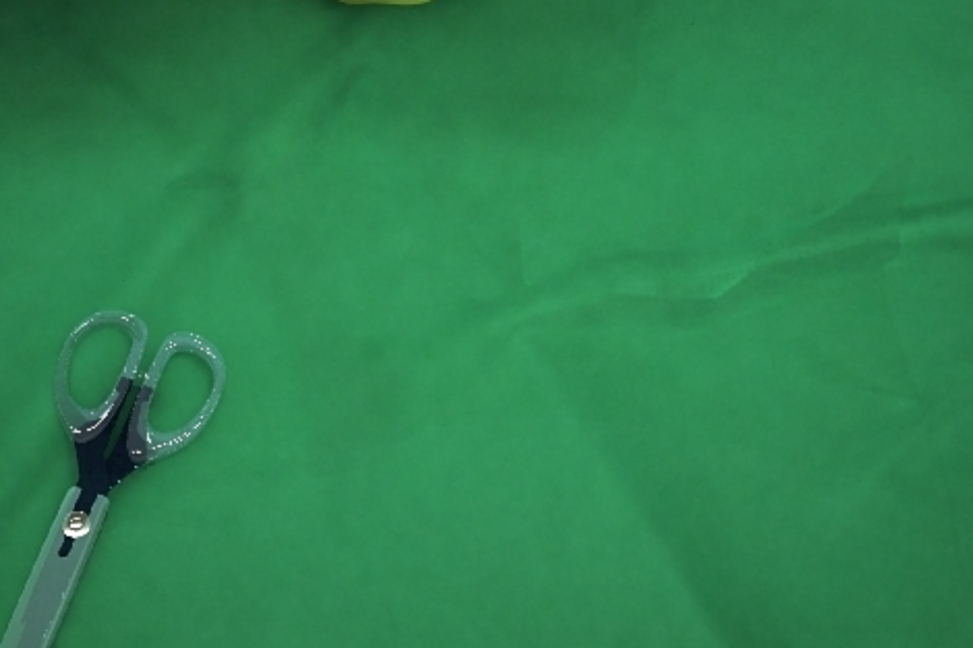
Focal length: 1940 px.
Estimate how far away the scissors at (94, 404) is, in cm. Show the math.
Real size ≈ 5.2 cm
Edge pixels: (58, 365), (149, 463)
Size in the image = √((149 − 58)² + (463 − 365)²) = 134 px
Distance from the camera = focal length × real size / size in the image = 1940 × 5.2 / 134 = 75.3 cm
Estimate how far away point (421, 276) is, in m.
0.782
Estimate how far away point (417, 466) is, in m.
0.737
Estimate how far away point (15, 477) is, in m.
0.709
